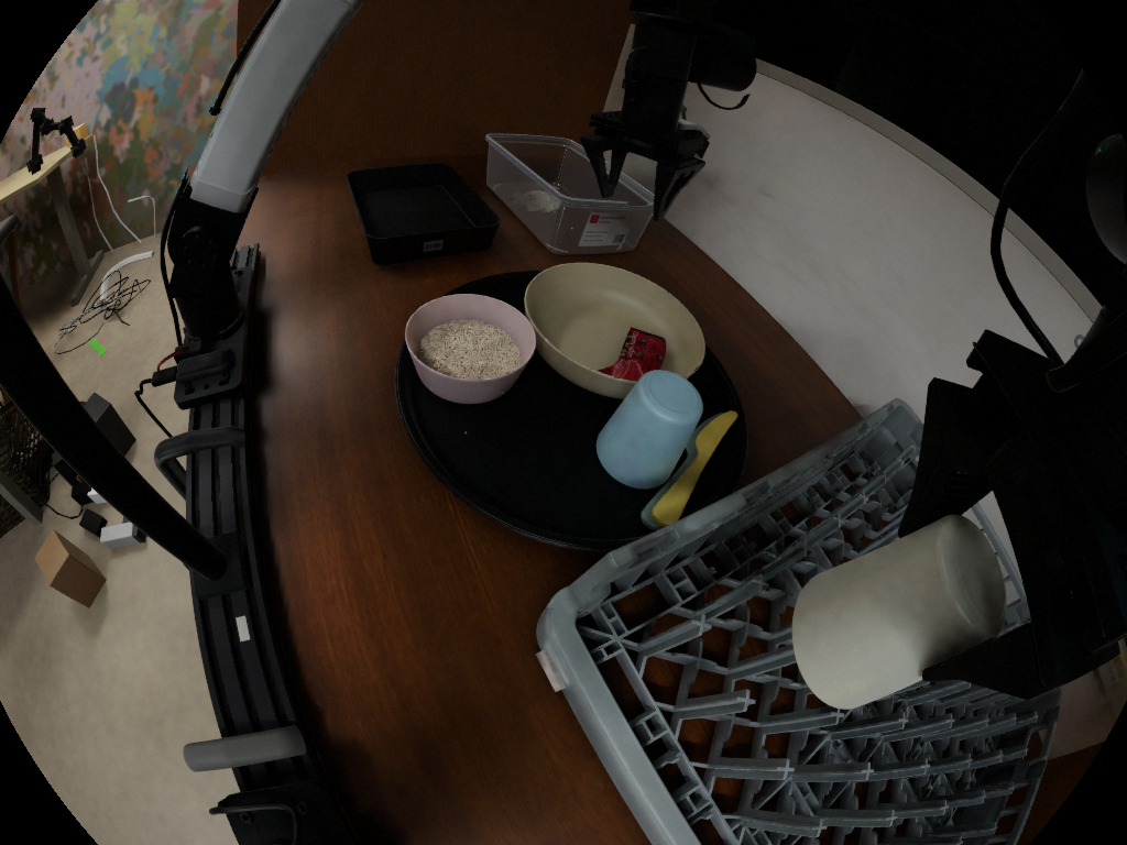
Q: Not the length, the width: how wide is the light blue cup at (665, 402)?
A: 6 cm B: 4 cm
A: A
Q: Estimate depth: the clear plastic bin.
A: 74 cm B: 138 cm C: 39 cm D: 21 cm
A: A
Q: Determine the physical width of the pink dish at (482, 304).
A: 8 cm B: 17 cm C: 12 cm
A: C
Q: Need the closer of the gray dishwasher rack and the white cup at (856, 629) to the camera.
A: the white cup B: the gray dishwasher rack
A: A
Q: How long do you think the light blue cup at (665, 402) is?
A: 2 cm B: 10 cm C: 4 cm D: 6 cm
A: B
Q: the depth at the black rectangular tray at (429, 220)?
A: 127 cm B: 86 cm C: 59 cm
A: C
